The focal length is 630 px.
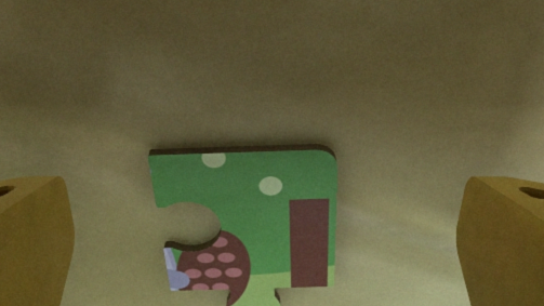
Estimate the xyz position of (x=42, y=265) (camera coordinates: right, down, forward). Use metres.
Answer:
(-0.034, 0.016, 0.092)

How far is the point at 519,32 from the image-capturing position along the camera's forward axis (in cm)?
12.3

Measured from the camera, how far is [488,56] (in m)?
0.13

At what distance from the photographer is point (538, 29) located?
123 mm

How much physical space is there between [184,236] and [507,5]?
0.287 ft

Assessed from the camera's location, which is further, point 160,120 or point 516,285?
point 160,120

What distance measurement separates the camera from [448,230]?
151 millimetres

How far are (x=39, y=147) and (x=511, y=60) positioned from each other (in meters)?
0.10

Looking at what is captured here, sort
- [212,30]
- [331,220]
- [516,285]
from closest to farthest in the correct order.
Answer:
[516,285]
[212,30]
[331,220]

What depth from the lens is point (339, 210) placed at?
14.8 centimetres

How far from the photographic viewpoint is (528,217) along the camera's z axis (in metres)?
0.08

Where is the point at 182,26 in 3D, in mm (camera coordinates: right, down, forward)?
(-17, -25, 122)

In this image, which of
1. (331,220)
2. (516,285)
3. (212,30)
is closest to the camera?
(516,285)

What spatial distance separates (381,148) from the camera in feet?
0.45

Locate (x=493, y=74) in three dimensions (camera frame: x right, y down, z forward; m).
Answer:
(0.045, -0.016, 0.128)

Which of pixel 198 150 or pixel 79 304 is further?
pixel 79 304

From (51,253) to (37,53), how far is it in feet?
0.16

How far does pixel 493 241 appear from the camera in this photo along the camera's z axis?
90 millimetres

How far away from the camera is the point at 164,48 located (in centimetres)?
12.4

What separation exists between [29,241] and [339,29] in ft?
0.23

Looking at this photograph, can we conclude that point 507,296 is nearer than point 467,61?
Yes

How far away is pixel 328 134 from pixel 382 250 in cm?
3.7

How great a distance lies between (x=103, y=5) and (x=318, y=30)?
0.137 ft
